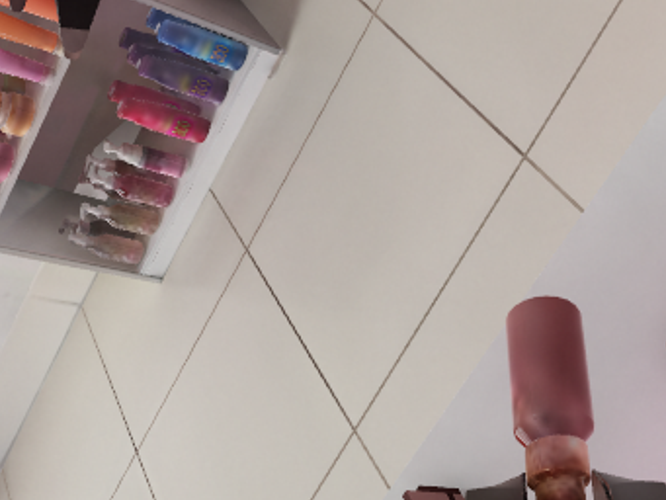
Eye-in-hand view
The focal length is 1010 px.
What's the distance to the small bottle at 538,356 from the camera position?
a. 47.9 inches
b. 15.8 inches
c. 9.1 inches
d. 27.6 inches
c
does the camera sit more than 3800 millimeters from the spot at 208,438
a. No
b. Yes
a
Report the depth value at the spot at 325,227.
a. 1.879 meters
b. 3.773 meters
a
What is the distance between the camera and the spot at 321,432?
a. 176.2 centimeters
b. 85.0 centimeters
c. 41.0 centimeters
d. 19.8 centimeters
a
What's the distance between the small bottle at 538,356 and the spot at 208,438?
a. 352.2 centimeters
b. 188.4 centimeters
b
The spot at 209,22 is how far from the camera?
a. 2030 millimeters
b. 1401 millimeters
a
